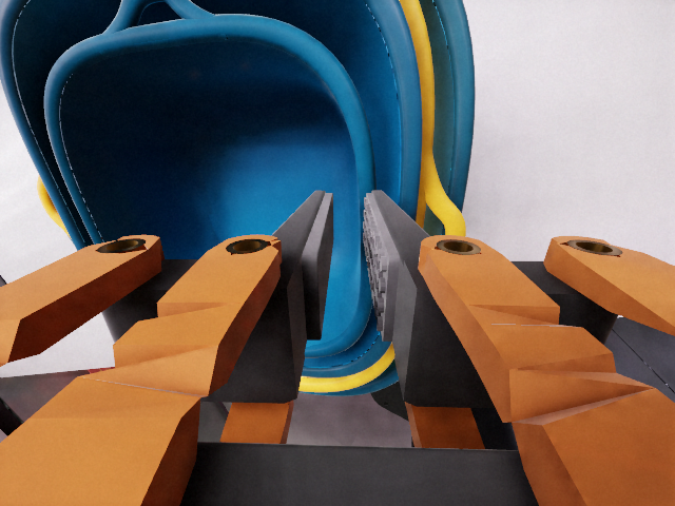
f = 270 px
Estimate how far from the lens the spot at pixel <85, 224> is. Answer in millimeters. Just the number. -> 166
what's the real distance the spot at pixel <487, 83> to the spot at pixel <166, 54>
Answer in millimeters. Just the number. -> 183
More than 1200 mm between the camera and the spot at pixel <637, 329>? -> Nope.
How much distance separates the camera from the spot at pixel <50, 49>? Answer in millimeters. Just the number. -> 135
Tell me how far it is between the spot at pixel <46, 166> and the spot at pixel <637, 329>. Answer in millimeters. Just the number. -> 899
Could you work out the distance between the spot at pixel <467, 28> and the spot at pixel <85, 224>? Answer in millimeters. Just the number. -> 219
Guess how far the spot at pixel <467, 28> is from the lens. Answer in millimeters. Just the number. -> 94
